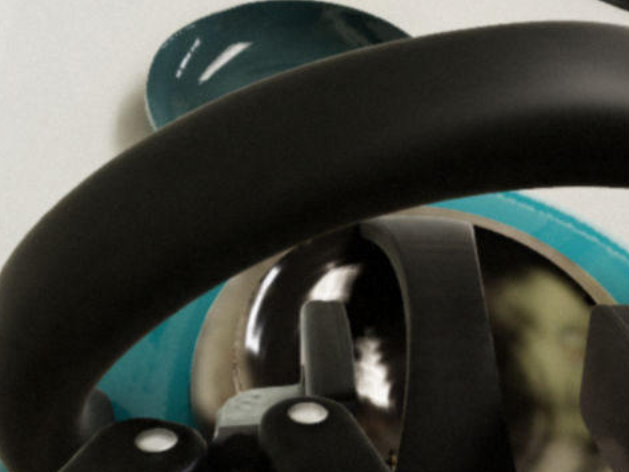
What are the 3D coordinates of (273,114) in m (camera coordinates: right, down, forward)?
(-0.005, -0.016, 0.132)

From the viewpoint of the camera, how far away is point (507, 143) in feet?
0.42

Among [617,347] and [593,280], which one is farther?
[593,280]

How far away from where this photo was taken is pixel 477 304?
0.18 meters

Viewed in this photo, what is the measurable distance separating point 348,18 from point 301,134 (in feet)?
1.07

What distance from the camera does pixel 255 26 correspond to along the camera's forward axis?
0.44 m

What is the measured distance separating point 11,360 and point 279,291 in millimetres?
73

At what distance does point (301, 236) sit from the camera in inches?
5.22

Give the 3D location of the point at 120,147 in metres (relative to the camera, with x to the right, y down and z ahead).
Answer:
(-0.081, -0.037, 0.407)

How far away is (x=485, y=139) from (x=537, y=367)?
9.1 centimetres

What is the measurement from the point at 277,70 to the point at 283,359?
0.849 feet

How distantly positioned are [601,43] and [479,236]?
0.09m

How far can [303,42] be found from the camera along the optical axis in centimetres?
44.7

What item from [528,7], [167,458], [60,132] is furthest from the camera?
[528,7]

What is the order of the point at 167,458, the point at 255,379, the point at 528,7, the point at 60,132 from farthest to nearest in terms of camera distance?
the point at 528,7
the point at 60,132
the point at 255,379
the point at 167,458

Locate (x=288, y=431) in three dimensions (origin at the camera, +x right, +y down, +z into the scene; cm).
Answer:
(-0.3, 2.3, 11.7)

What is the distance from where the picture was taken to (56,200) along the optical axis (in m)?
0.39

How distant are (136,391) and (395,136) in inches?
3.69

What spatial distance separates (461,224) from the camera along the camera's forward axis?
206mm

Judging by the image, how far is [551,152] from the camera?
13.0 centimetres

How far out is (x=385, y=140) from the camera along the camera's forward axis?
4.97 inches

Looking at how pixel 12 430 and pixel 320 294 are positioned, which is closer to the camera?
pixel 12 430

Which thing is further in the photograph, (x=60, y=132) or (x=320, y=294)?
(x=60, y=132)
